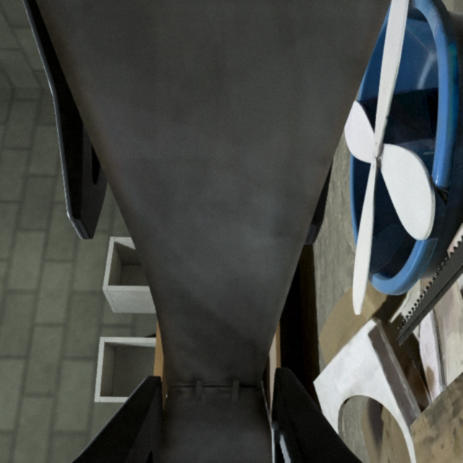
Going 0.2 meters along the direction the fingers point: short of the white fan blades seen at (405, 189) still? yes
Robot self-check: advance 0.06 meters in gripper direction; still short of the hand saw seen at (455, 268)? yes
to reach the hand saw seen at (455, 268) do the jaws go right? yes
Is the white fan blades seen at (405, 189) leftwards compared to the claw? no
